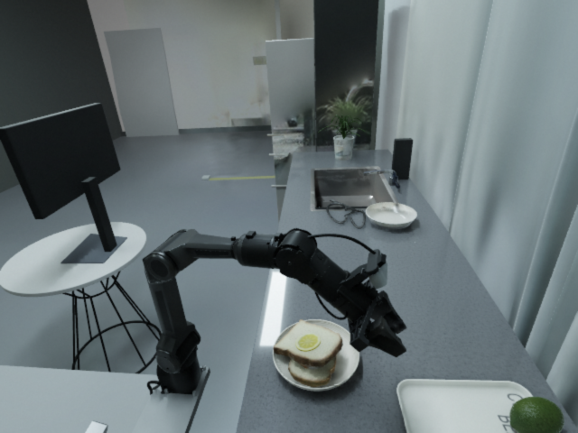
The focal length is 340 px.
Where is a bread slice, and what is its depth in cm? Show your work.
Location: (318, 375)
Opposite edges: (289, 373), (334, 370)
Span in pixels = √((334 - 289)² + (373 - 370)²) = 45 px
True span ≈ 9.5 cm
Distance from the camera = focal length · true span / span in pixels = 340 · 9.5 / 45 = 71.8 cm
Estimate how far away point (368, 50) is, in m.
2.046
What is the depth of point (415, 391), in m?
0.695
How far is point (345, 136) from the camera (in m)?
2.097
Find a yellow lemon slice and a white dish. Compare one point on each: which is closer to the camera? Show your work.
Yellow lemon slice: at (306, 339), depth ≈ 76.0 cm
White dish: at (400, 212), depth ≈ 140.6 cm
Depths: 76.0 < 140.6
Answer: yellow lemon slice
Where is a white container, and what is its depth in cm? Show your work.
Location: (344, 152)
Opposite edges: (341, 160), (345, 116)
Span in pixels = √((345 - 341)² + (160 - 116)²) = 44 px
True span ≈ 26.6 cm
Distance from the camera = focal length · true span / span in pixels = 340 · 26.6 / 44 = 205.5 cm
